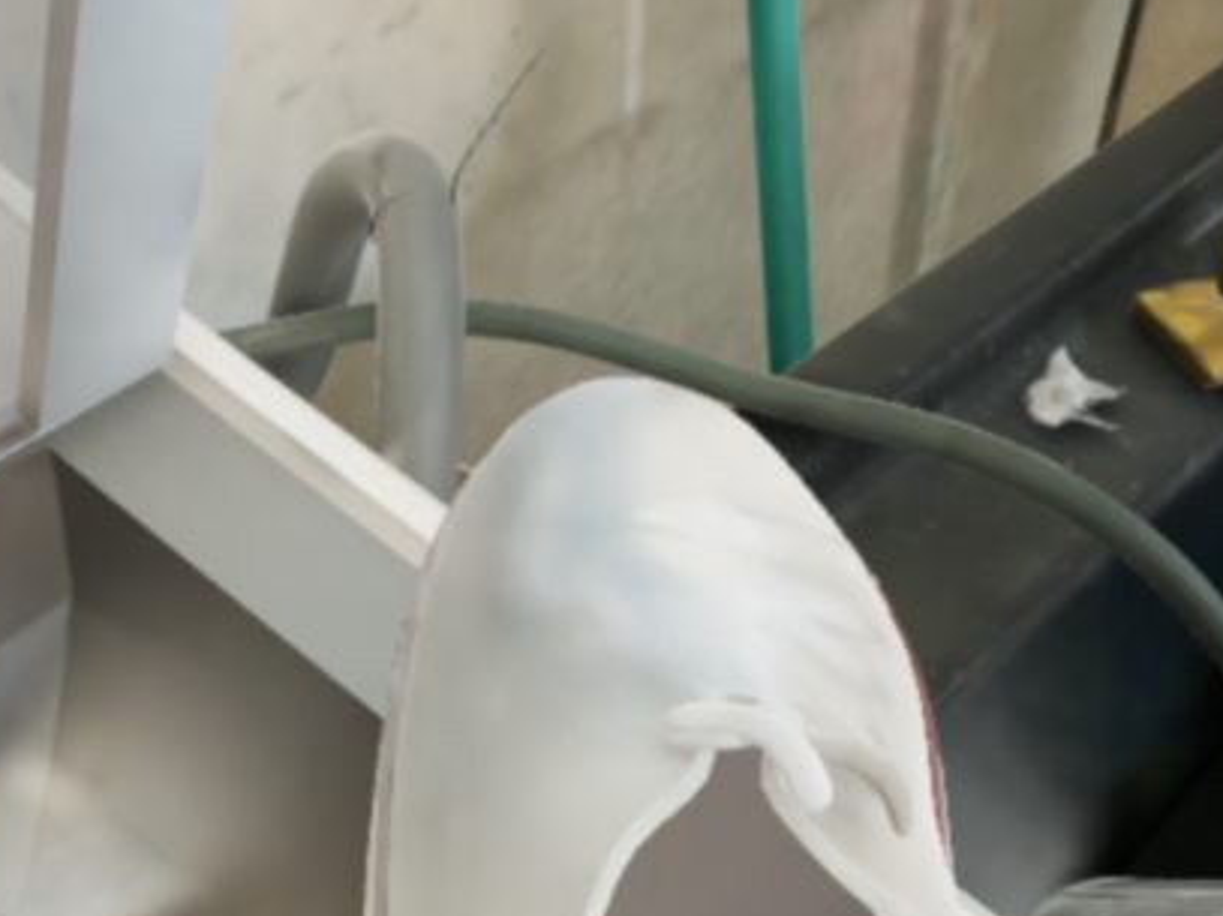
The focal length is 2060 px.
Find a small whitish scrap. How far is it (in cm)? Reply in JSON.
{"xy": [1071, 391], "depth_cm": 73.9}
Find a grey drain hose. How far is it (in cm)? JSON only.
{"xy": [374, 157], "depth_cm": 64.5}
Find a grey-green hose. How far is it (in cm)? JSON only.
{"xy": [773, 391], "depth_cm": 66.1}
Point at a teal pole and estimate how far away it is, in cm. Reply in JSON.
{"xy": [773, 166], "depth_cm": 95.9}
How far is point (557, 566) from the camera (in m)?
0.263
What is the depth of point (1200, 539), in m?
0.780
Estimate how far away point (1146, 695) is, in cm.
81.6
